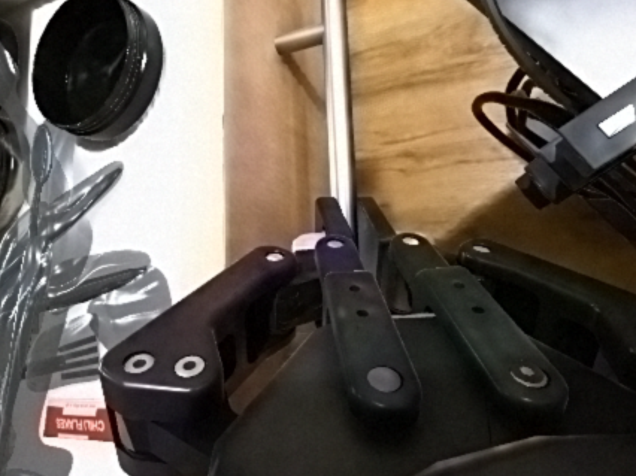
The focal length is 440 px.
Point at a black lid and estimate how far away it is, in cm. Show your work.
Location: (111, 75)
Endpoints: (65, 129), (130, 0)
Size in pixels = sqrt((130 - 65)^2 + (129 - 0)^2) = 144 px
True size ≈ 9.2 cm
Depth = focal length * true size / size in pixels = 440 * 9.2 / 144 = 28.1 cm
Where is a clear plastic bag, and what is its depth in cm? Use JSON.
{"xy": [18, 324], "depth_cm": 27.8}
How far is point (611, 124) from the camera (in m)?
0.124
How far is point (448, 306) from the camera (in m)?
0.094
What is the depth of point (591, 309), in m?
0.102
